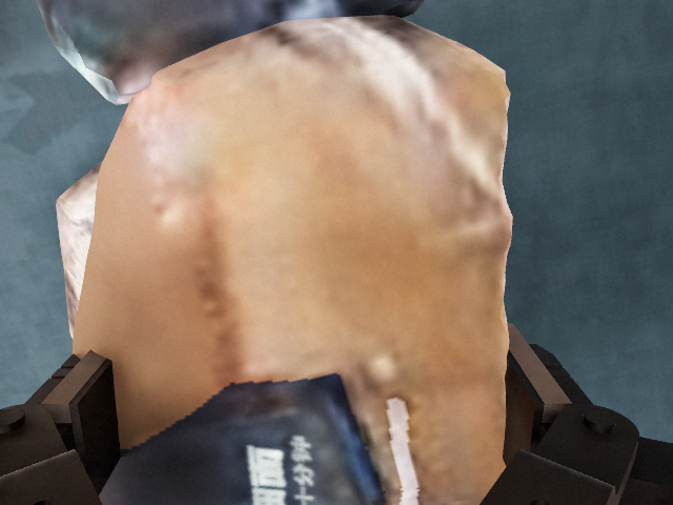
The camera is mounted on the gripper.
**Question:** What's the distance from my viewpoint to point x=644, y=61? Reply in plain English.
**Answer:** Point x=644, y=61 sits about 8.2 in away.

**Question:** Tell me how far it is between point x=593, y=51 and point x=343, y=221. Reply in plain English.
**Answer:** Estimated: 6.4 in.

**Question:** What's the distance to point x=564, y=0 from the camera position? Reply in plain English.
**Answer:** 7.9 in or so.

**Question:** Work out whether point x=49, y=305 or point x=343, y=221 is the more distant one. Reply in plain English.
**Answer:** Point x=49, y=305 is deeper.

**Question:** Along the viewing direction, how far away is point x=202, y=344? Reply in plain English.
**Answer:** It's about 4.2 in away.

